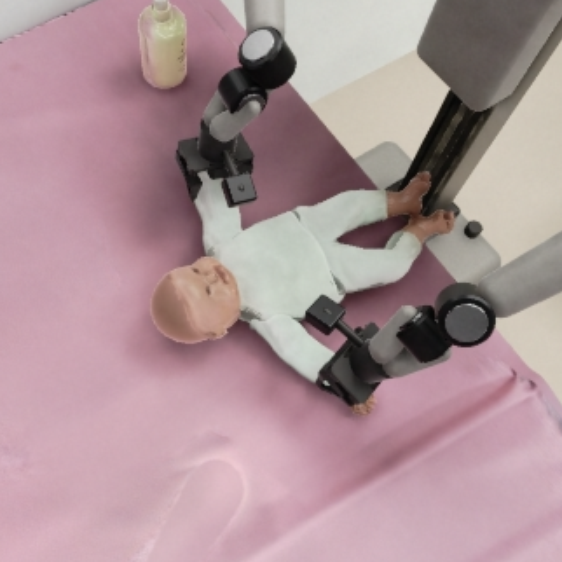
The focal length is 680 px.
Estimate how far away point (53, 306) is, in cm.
105.6
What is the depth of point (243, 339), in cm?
104.0
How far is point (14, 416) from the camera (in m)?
0.986
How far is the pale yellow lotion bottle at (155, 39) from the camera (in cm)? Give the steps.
Actual size ≈ 7.9 cm
Opposite edges: (139, 39), (186, 39)
Size in the image = 186 - 139 = 47 px
Distance from the camera = focal length × actual size / size in the image = 680 × 7.9 / 47 = 114.3 cm
